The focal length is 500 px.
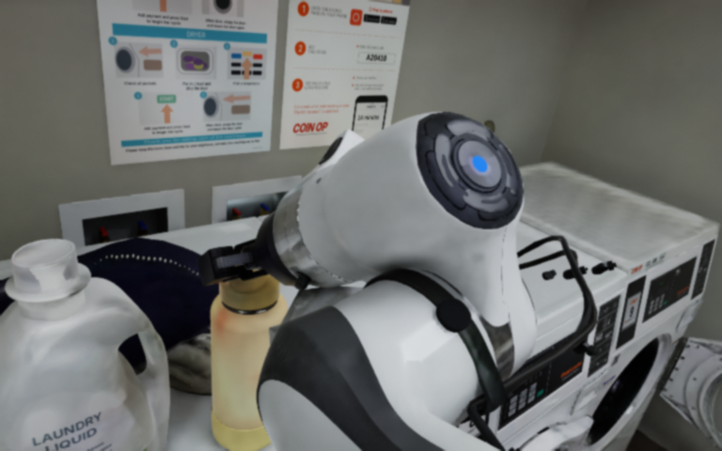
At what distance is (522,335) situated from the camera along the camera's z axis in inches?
11.65

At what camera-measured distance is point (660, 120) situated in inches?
73.75

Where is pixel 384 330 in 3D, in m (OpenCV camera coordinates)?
(0.012, 0.054, 0.256)

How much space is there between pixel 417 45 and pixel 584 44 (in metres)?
0.903

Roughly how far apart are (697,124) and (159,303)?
1.886m

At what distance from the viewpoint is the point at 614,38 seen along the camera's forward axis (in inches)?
76.50

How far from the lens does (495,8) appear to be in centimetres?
168.5

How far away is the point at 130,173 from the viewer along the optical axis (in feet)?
3.801

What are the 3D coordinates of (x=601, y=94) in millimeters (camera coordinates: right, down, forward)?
(968, -529, 2019)

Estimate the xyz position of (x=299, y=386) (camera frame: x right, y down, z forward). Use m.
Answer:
(-0.029, 0.076, 0.238)

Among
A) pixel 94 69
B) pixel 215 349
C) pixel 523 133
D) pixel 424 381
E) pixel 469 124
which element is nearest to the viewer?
pixel 424 381

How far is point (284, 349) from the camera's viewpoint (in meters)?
0.255

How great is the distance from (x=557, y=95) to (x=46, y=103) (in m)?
1.888

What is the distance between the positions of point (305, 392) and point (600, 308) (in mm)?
1115

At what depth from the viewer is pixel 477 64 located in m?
1.742

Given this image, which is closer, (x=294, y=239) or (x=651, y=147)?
(x=294, y=239)

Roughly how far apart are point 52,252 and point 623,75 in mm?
2061

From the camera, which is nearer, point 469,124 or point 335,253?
point 469,124

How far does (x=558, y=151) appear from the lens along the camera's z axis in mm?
2201

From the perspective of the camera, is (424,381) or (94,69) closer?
(424,381)

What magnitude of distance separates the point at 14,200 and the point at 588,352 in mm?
1131

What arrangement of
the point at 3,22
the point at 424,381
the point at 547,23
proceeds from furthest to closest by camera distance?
the point at 547,23 > the point at 3,22 > the point at 424,381

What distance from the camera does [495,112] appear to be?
1.922m
